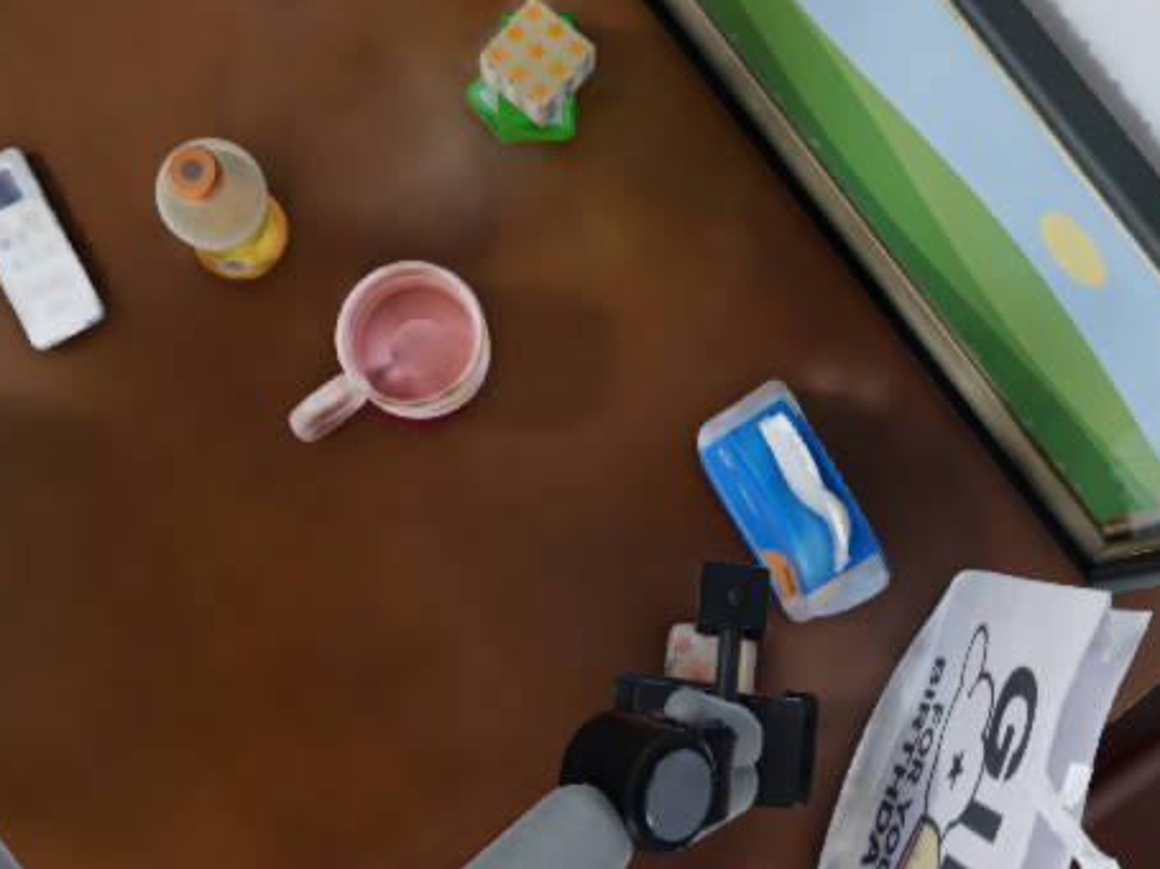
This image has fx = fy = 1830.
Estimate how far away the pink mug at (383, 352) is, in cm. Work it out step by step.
Physical span ≈ 9.0 cm
Edge pixels: (368, 274), (396, 413)
Apparent span = √((396 − 368)² + (413 − 274)²) = 142 px
Distance from the camera = focal length × physical span ÷ apparent span = 1830 × 9.0 ÷ 142 = 116.0 cm
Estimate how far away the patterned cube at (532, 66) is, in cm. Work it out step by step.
Physical span ≈ 6.5 cm
Edge pixels: (505, 97), (569, 24)
Apparent span = √((569 − 505)² + (97 − 24)²) = 97 px
Distance from the camera = focal length × physical span ÷ apparent span = 1830 × 6.5 ÷ 97 = 122.6 cm
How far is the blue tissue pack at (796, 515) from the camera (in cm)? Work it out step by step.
Physical span ≈ 14.7 cm
Edge pixels: (733, 406), (850, 608)
Apparent span = √((850 − 733)² + (608 − 406)²) = 233 px
Distance from the camera = focal length × physical span ÷ apparent span = 1830 × 14.7 ÷ 233 = 115.5 cm
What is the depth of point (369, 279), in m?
1.16
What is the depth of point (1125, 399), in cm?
106.4
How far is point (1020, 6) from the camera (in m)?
0.92
